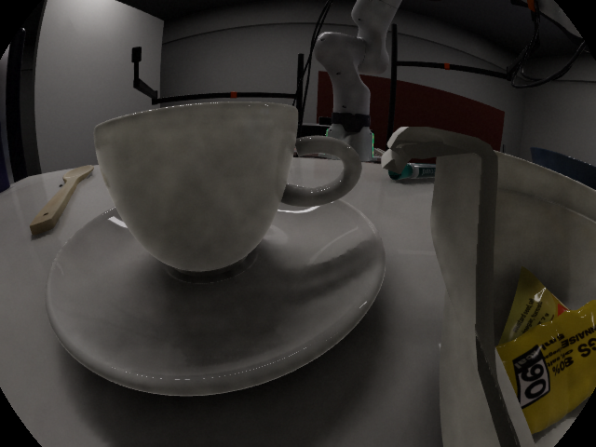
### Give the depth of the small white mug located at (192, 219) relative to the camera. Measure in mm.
47 mm

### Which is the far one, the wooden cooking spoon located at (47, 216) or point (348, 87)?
point (348, 87)

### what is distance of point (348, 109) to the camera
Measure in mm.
592 mm

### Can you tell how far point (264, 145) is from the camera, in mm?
48 mm

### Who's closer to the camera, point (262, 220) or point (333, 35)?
point (262, 220)

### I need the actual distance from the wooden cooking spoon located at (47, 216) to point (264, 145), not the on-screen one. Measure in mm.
186 mm

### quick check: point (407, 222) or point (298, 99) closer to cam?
point (407, 222)

